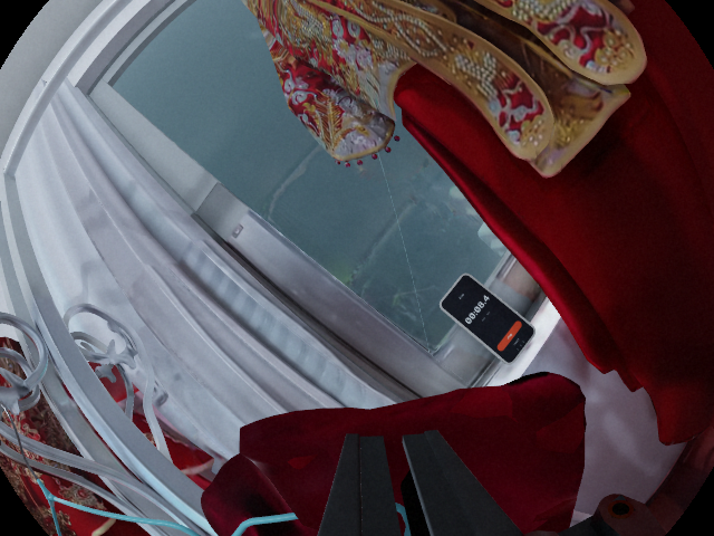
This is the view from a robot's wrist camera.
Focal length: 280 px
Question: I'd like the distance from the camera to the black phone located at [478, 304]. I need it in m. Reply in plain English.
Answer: From the lens, the black phone located at [478, 304] is about 0.443 metres away.

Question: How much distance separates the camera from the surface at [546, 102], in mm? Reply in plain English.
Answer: The range from the camera to the surface at [546, 102] is 133 millimetres.

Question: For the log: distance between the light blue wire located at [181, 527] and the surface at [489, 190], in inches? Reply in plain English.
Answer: The Euclidean distance from the light blue wire located at [181, 527] to the surface at [489, 190] measures 13.4 inches.

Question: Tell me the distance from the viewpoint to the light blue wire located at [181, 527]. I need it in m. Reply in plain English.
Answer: The light blue wire located at [181, 527] appears at a camera distance of 0.068 metres.

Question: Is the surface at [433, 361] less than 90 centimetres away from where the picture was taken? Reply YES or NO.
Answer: YES

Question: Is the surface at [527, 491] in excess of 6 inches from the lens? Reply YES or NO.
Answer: NO

